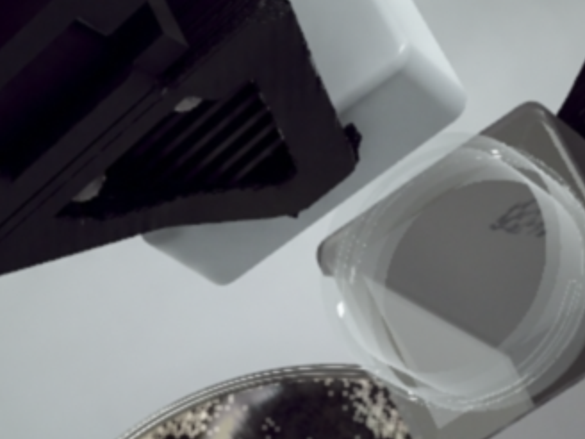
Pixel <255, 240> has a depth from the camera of 0.41 m.
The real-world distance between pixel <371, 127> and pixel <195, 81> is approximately 0.07 m.
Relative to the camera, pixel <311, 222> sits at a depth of 0.42 m.
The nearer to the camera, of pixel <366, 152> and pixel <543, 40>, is pixel <366, 152>.
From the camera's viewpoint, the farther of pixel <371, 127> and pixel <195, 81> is pixel <371, 127>.
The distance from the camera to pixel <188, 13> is 0.34 m.
